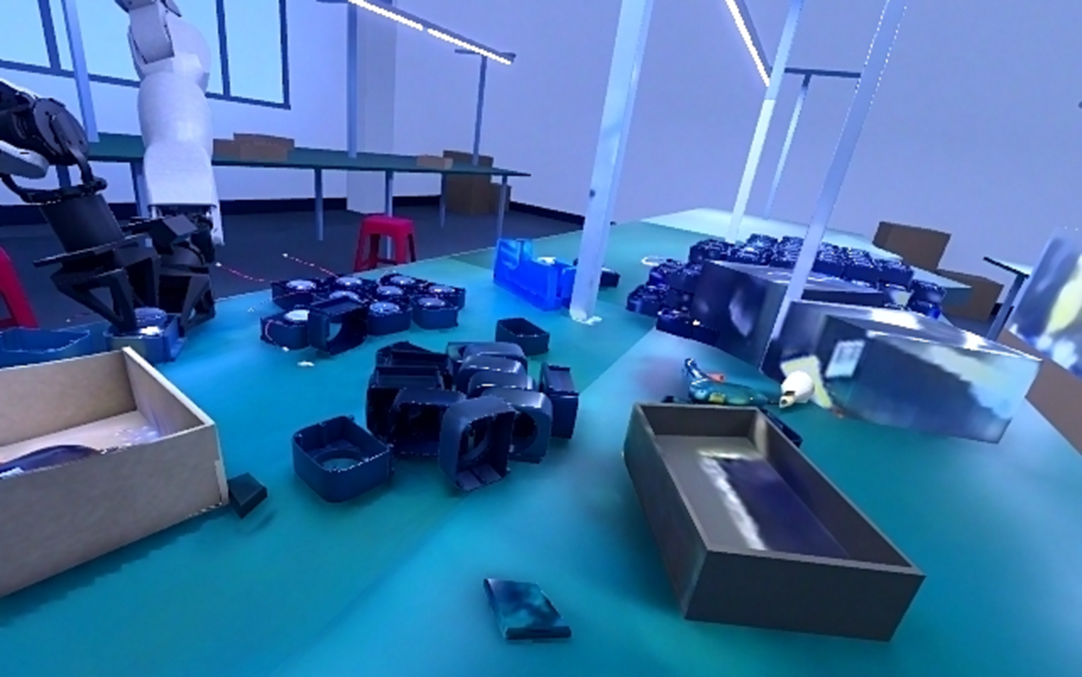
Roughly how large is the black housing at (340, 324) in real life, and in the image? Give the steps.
Physical span: about 8.8 cm
Edges: (307, 324), (368, 324)
Span in the image = 368 - 307 = 61 px
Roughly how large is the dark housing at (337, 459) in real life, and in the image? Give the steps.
Physical span: about 7.9 cm
Edges: (296, 473), (383, 444)
Span in the image = sqrt((383 - 296)^2 + (473 - 444)^2) = 92 px
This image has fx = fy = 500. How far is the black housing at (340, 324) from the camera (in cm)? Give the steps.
Distance = focal length * physical span / span in the image = 500 * 8.8 / 61 = 72.1 cm
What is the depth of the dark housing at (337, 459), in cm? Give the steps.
Distance = focal length * physical span / span in the image = 500 * 7.9 / 92 = 42.9 cm
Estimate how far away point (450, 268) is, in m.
1.22
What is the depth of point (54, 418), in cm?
45.6
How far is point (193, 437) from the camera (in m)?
0.38
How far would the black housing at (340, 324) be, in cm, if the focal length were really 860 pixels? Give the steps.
Distance = focal length * physical span / span in the image = 860 * 8.8 / 61 = 124.1 cm
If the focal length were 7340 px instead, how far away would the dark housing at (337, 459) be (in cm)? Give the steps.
Distance = focal length * physical span / span in the image = 7340 * 7.9 / 92 = 630.3 cm
